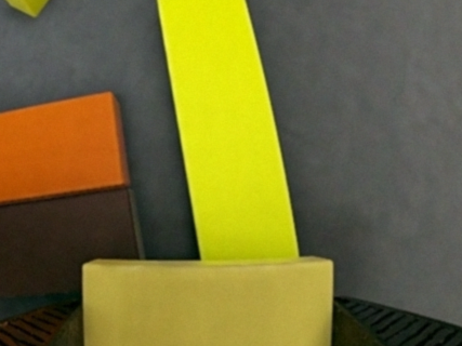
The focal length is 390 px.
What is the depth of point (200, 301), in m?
0.08
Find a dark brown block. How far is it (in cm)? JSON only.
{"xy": [22, 247], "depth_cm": 10.7}
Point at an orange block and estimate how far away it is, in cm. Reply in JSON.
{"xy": [76, 131], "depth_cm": 11.3}
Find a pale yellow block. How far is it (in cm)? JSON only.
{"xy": [129, 332], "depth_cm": 7.9}
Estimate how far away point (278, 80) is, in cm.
12.9
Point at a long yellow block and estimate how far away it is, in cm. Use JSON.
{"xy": [225, 123], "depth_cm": 11.2}
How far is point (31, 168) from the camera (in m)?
0.11
